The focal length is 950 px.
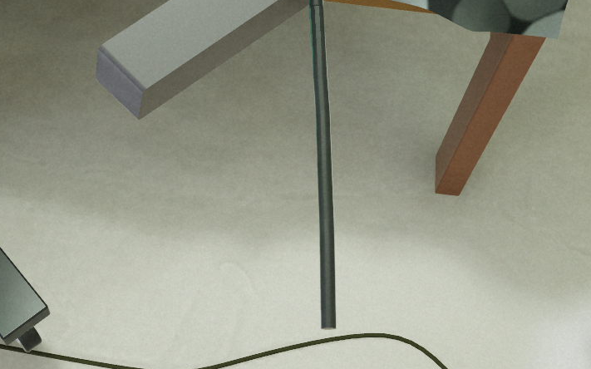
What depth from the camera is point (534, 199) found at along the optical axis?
5.352ft

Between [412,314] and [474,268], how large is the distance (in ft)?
0.437

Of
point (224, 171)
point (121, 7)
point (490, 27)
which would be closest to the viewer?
point (490, 27)

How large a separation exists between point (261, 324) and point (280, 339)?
3.8 cm

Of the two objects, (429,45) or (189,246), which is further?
(429,45)

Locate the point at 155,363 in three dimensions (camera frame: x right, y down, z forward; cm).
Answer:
(-21.4, 27.4, 144.3)

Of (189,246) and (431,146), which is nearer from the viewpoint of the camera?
(189,246)

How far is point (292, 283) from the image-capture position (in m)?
1.522

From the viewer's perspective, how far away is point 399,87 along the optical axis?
1710mm

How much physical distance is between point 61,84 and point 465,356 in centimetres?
82.2

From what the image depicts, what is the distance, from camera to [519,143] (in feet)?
5.508

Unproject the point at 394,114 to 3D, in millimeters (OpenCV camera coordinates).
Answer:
(174, -123, 1684)

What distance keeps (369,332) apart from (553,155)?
1.537 feet

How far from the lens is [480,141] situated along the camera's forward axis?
1.452m

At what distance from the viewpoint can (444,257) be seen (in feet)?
5.142

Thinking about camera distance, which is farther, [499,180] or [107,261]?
[499,180]

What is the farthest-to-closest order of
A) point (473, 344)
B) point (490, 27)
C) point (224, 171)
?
point (224, 171) > point (473, 344) > point (490, 27)

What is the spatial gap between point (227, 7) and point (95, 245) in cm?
123.7

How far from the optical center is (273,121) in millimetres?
1655

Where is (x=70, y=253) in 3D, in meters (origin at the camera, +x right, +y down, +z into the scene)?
(-0.362, 0.110, 1.512)

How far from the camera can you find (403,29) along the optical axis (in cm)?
176.9

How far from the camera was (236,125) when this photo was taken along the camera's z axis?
5.400ft

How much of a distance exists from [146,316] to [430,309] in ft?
1.475
